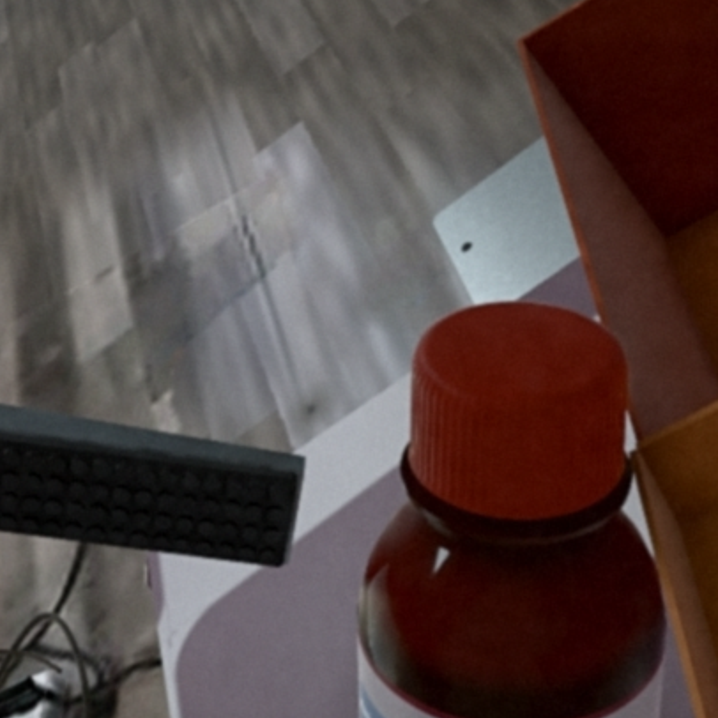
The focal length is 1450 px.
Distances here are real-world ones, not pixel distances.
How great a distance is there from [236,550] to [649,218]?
129 millimetres

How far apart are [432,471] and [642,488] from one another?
0.031m

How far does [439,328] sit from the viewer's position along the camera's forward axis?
203mm

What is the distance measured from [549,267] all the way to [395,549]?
2.784ft

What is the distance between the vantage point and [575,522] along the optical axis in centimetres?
19.7

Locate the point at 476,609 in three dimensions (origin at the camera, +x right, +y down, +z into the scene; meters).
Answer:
(0.016, 0.034, 0.201)

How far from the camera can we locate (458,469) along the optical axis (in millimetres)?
195

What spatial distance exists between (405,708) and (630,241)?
121 millimetres

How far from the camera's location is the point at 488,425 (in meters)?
0.189

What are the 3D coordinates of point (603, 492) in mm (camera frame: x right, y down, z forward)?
(33, 18, 199)

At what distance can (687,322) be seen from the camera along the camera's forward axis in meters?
0.305

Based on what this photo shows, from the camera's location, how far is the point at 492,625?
20.1 centimetres

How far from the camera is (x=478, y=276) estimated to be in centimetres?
108.8

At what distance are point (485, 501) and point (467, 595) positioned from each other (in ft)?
0.050

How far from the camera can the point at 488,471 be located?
7.58 inches

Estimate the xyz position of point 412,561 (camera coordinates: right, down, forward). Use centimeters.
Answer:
(0.8, 2.9, 20.9)

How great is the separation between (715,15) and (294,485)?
13.3 cm

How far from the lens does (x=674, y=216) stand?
33.4 cm
